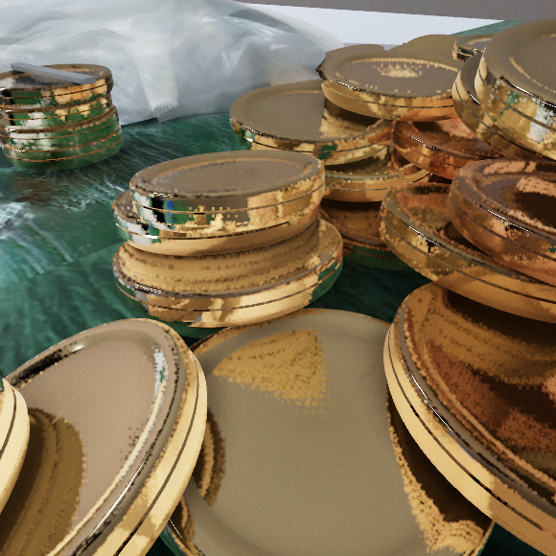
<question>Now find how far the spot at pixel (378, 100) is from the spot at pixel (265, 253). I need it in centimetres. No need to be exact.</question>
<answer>around 9 cm</answer>
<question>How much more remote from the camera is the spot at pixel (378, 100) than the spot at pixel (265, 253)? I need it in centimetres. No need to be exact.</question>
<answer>around 5 cm</answer>
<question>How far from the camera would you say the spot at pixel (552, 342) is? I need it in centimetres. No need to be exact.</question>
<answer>around 11 cm</answer>
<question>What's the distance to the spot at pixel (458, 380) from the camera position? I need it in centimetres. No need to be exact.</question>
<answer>around 9 cm</answer>
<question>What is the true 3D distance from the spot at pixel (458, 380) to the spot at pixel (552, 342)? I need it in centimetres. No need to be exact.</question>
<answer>around 4 cm</answer>
